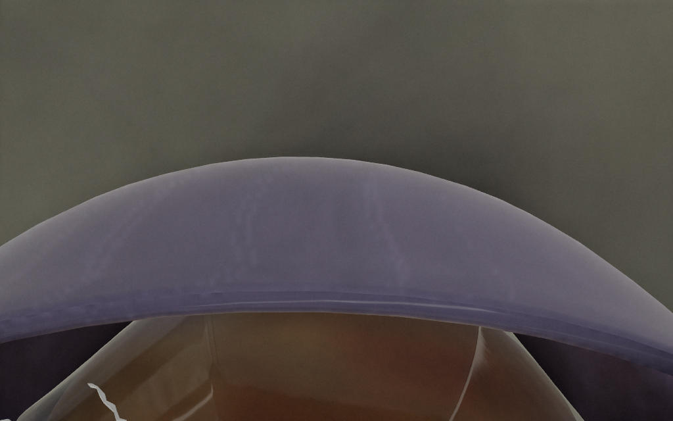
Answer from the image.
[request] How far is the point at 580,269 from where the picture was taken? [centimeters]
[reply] 5.3
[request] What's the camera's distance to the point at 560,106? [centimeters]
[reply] 12.3
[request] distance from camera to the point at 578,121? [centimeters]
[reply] 12.3
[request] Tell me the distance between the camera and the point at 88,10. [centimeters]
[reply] 11.8
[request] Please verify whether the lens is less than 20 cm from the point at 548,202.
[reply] Yes
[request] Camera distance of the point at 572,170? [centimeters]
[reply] 12.6
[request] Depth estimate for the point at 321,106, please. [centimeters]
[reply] 12.2
